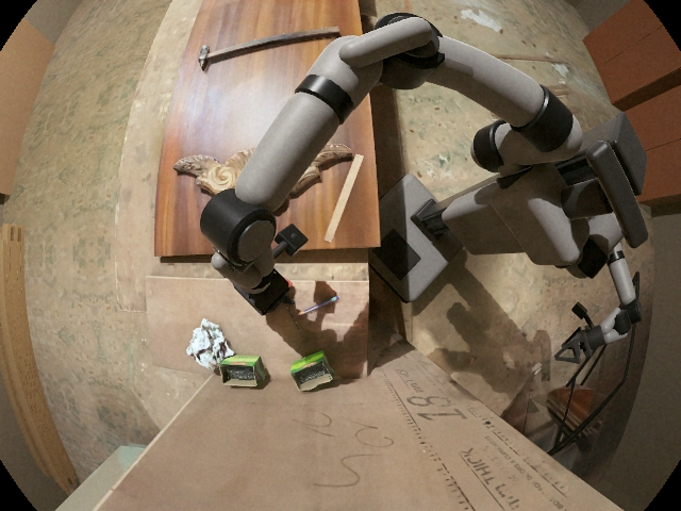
the light wooden strip at <334, 217> ↔ the point at <235, 457> distance: 478 mm
viewer distance to the light wooden strip at <334, 217>: 571 mm
farthest of the crumpled paper at <209, 351> and the point at <242, 490>: The crumpled paper at <209, 351>
depth offset the green nail box at <256, 359> relative to the point at <298, 142>: 317 mm
farther target (the hammer at <313, 33>, the point at <235, 457>): The hammer at <313, 33>
